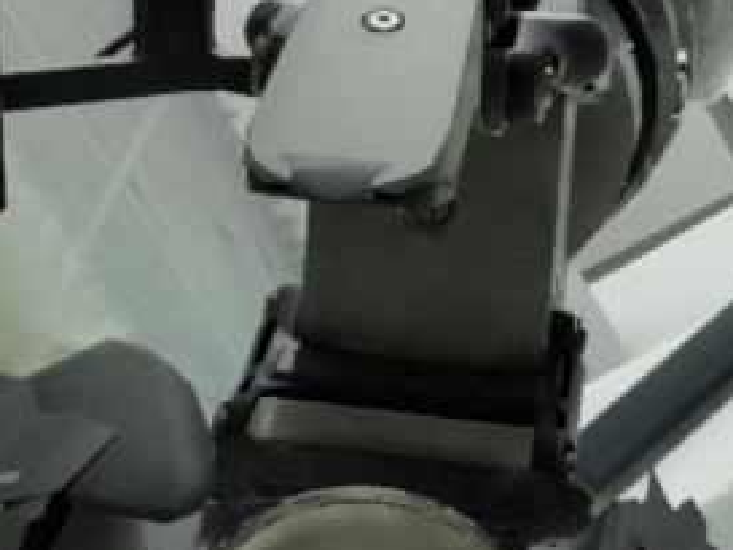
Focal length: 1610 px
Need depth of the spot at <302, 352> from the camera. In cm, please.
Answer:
Approximately 24 cm.
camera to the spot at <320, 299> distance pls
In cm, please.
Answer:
Approximately 24 cm.
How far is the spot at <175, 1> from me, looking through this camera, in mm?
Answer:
Approximately 299 mm.
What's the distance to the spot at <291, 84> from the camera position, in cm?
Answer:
Approximately 17 cm.
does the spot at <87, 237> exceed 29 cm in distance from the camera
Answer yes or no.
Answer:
Yes.
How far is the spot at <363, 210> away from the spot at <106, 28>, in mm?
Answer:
Approximately 612 mm.
